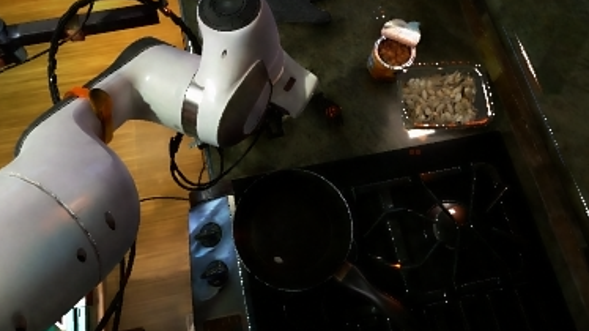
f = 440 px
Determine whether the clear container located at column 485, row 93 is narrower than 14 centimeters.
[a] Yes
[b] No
[b] No
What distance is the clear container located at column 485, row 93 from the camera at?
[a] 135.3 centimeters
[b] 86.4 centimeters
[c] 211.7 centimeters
[b] 86.4 centimeters
